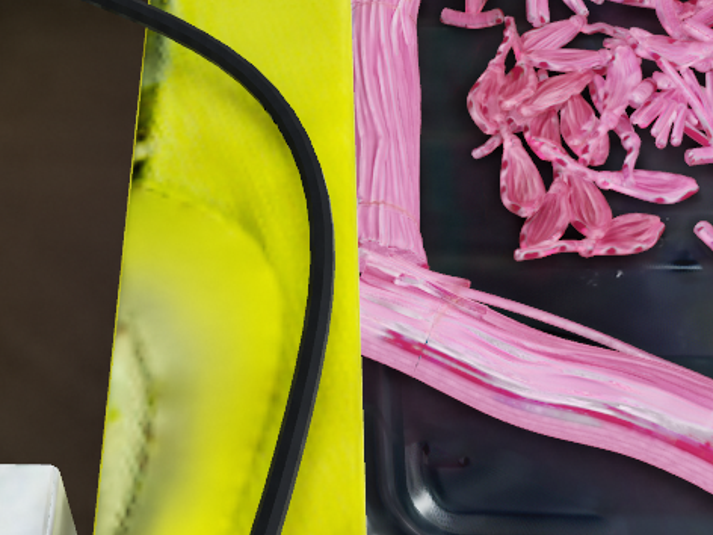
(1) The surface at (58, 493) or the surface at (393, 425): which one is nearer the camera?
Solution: the surface at (58, 493)
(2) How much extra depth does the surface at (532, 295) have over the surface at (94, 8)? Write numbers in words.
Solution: two hundred sixty-six millimetres
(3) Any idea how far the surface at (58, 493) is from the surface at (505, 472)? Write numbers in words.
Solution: five hundred fifty-six millimetres
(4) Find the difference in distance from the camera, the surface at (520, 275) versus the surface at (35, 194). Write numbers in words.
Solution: three hundred fifty-two millimetres
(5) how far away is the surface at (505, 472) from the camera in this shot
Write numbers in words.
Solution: nine hundred twelve millimetres
